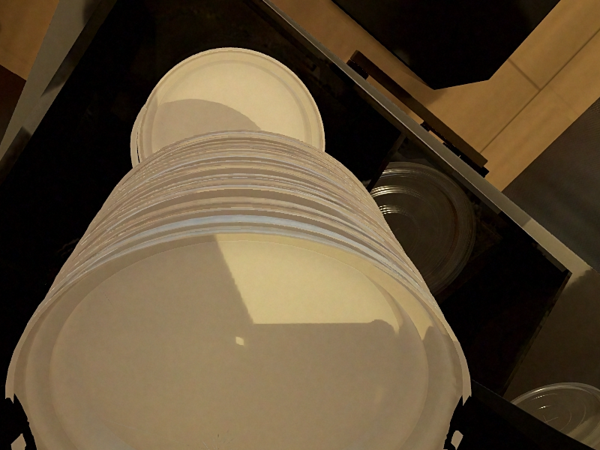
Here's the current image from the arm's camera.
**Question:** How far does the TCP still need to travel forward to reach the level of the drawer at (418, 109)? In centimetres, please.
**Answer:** 25.8 centimeters

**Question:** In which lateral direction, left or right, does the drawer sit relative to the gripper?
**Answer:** right

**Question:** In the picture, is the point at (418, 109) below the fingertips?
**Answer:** no

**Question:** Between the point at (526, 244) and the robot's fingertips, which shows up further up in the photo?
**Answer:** the point at (526, 244)

